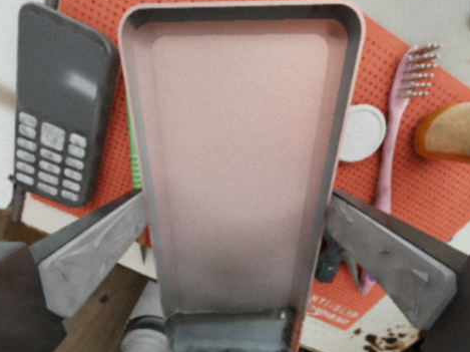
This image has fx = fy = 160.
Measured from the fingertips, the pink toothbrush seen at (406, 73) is 12.0 cm away.
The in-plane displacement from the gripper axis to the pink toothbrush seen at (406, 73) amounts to 9.4 cm right and 6.1 cm up.
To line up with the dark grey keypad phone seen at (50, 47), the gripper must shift left.
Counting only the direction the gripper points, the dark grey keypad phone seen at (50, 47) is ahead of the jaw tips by 3.4 cm.
